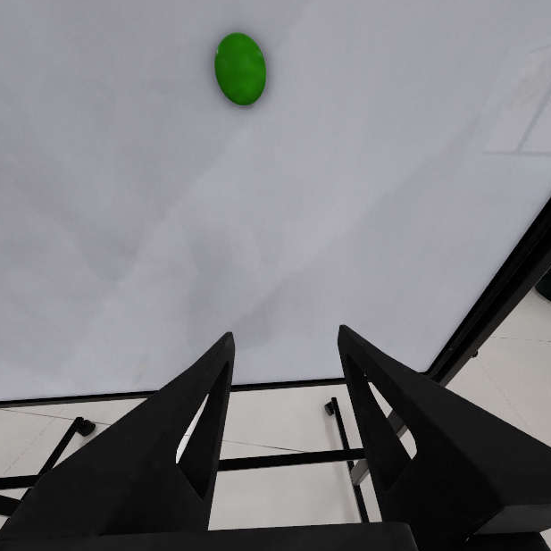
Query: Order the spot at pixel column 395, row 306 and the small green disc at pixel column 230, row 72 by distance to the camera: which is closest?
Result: small green disc at pixel column 230, row 72
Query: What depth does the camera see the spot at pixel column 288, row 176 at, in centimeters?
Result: 16.1
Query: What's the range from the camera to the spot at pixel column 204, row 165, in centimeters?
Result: 15.6
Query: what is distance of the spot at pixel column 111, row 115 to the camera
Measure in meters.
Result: 0.140
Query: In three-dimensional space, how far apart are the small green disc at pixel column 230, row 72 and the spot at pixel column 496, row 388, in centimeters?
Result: 178.4
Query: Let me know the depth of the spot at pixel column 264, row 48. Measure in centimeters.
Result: 12.4
